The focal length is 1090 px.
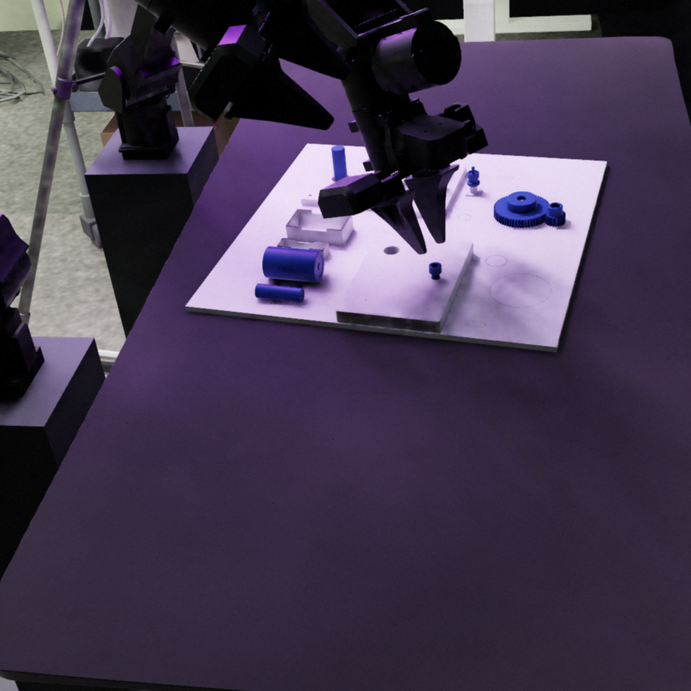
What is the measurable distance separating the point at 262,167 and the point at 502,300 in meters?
0.439

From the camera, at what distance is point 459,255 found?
1137mm

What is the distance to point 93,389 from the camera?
1113 millimetres

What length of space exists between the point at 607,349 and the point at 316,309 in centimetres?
29.0

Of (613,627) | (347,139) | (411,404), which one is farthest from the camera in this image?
(347,139)

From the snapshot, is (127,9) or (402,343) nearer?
(402,343)

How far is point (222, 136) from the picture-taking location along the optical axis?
277.6cm

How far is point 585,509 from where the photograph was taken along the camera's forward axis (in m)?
0.853

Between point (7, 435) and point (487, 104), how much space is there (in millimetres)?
805

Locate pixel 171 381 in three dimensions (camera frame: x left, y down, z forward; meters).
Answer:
(0.165, 0.034, 1.037)

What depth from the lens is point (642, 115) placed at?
1412mm

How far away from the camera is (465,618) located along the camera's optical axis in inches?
30.61

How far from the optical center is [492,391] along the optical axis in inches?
38.65

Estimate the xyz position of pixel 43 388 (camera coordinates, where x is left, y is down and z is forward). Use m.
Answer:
(0.291, 0.041, 1.050)

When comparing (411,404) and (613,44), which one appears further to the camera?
(613,44)

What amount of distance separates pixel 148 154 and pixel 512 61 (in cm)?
55.6

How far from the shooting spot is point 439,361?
40.37 inches
